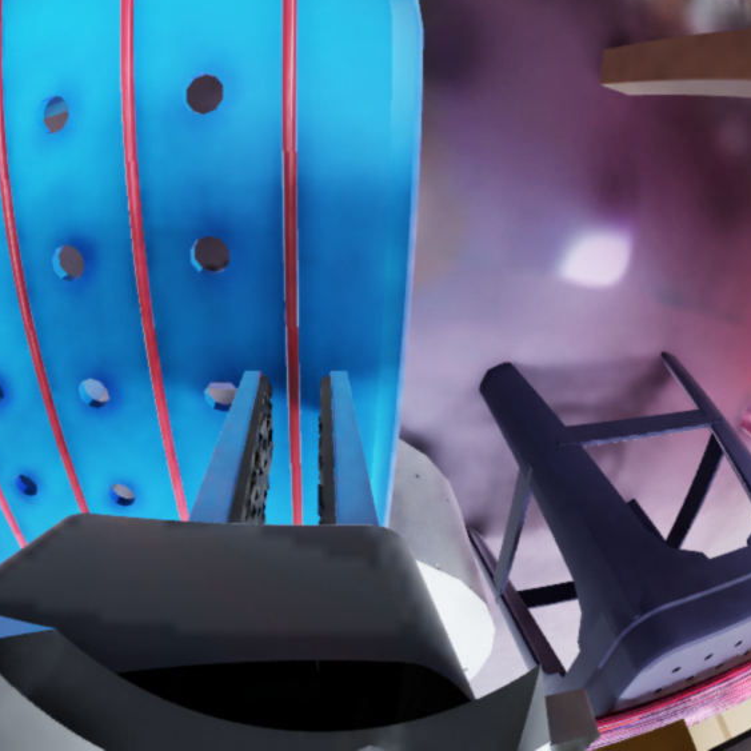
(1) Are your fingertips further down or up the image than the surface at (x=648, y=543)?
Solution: Up.
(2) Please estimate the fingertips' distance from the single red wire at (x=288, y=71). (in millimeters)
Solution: 85 mm.
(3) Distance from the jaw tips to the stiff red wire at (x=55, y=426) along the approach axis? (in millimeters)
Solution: 12 mm.
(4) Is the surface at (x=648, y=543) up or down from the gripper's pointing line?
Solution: Down.
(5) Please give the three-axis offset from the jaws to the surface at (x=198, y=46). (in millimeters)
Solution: Left: 23 mm, then up: 92 mm, then forward: 14 mm.
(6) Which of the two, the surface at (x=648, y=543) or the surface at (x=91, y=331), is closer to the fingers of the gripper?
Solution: The surface at (x=91, y=331).
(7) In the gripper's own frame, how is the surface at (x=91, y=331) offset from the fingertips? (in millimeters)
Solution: Left: 61 mm, then up: 17 mm, then forward: 15 mm.
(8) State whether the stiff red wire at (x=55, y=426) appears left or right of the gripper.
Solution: Left.
